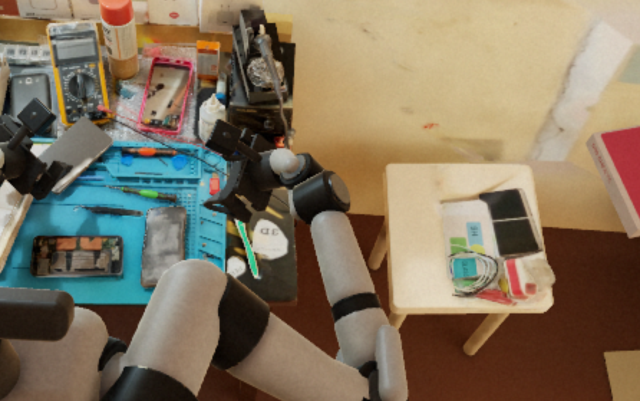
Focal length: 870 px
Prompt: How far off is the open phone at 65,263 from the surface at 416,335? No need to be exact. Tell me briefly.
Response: Best guess: 108 centimetres.

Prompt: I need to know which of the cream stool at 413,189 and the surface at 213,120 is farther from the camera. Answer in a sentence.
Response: The cream stool at 413,189 is further.

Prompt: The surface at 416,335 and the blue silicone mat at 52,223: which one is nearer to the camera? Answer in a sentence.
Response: The nearer one is the blue silicone mat at 52,223.

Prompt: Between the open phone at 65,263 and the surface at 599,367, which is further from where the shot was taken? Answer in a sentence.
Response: The surface at 599,367 is more distant.

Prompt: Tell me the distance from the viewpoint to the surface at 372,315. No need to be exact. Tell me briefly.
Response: Roughly 109 centimetres.

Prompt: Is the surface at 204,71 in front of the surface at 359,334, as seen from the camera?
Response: No

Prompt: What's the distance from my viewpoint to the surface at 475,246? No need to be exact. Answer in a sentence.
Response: I'd say 187 centimetres.

